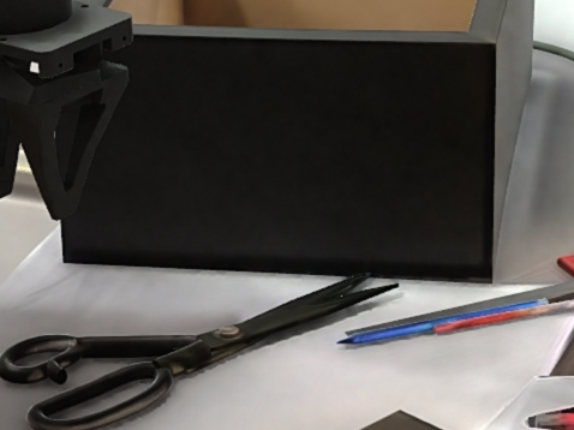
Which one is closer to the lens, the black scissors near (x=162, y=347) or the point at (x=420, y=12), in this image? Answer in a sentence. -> It looks like the black scissors near (x=162, y=347) is nearer.
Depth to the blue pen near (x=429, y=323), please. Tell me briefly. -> Around 1.54 m.
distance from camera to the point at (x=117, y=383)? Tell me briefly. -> Looks like 1.48 m.
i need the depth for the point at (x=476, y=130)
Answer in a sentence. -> I'd estimate 1.56 m.
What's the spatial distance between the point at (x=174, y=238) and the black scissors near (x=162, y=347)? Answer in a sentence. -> I'd say 0.12 m.
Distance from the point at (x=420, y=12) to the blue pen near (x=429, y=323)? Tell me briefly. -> Straight line: 0.43 m.
